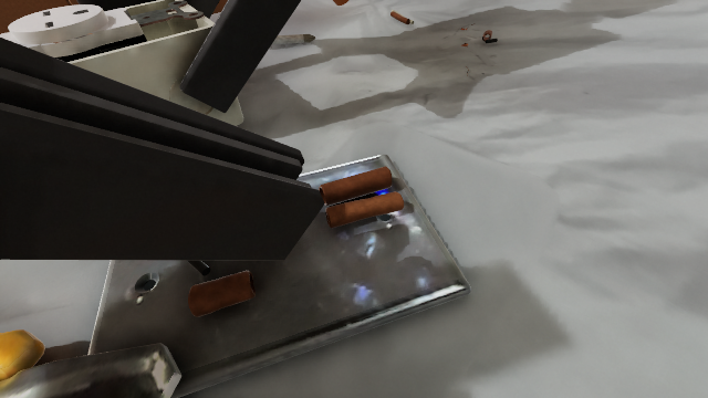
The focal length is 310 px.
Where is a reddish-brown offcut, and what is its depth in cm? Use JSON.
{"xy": [386, 202], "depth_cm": 11.0}
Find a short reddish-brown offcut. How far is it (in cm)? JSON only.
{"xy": [230, 294], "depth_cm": 8.9}
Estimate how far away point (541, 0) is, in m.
0.287
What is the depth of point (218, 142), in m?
0.065
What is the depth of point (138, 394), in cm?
7.4
